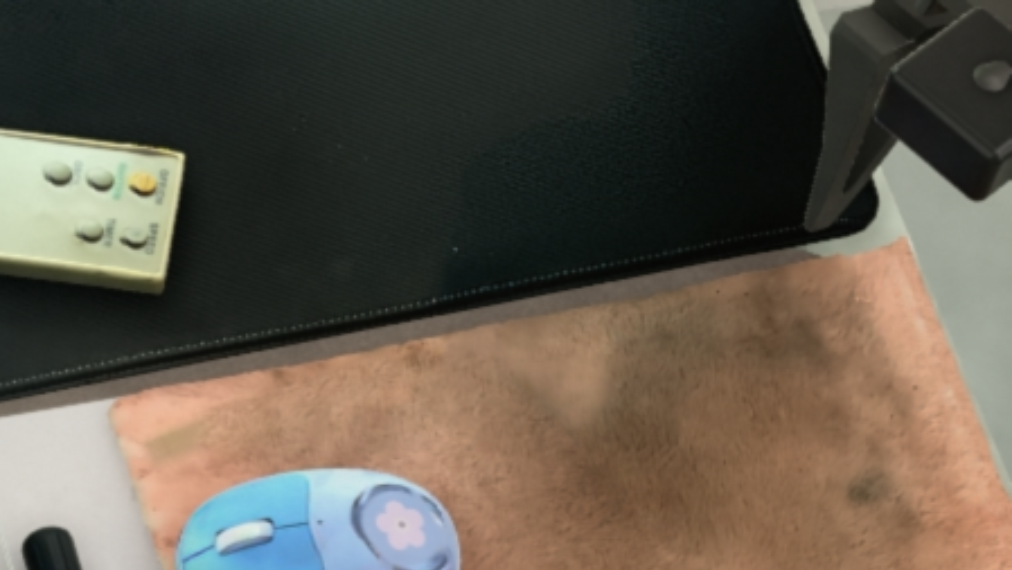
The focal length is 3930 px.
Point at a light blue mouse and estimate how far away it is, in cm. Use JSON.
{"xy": [379, 535], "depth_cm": 127.0}
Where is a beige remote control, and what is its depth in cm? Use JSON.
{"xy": [100, 226], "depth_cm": 134.4}
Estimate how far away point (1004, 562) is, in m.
1.317
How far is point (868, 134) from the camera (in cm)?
123.2
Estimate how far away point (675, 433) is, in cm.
133.4
